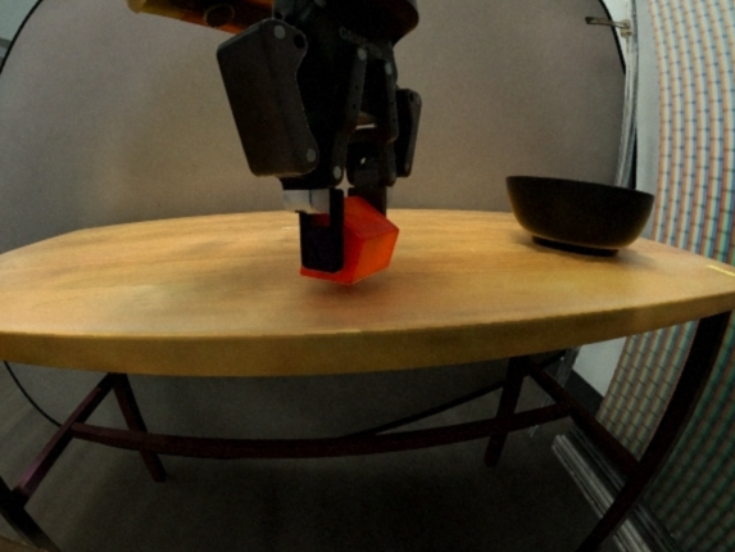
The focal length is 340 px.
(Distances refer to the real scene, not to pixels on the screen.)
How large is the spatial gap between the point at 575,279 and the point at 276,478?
94.8 cm

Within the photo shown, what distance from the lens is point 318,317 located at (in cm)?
13.4

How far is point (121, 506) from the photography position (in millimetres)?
602

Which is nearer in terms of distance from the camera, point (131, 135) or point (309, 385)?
point (131, 135)

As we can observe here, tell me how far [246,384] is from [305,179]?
809mm

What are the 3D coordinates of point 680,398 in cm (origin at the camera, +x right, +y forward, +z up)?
(43.8, 30.1, -16.4)

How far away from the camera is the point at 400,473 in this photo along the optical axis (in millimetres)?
868

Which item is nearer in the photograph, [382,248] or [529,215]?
[382,248]

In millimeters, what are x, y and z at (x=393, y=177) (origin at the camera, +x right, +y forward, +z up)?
(14, 176, 53)

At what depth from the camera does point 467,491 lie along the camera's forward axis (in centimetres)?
78.5

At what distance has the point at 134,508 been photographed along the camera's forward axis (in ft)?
1.999

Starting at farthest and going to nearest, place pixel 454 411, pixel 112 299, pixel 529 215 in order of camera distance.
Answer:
pixel 454 411
pixel 529 215
pixel 112 299

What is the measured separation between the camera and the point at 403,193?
73.7cm

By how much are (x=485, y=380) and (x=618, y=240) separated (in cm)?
75.5

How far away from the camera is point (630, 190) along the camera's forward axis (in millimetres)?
222

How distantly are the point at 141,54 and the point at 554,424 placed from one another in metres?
1.694

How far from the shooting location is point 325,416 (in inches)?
34.18
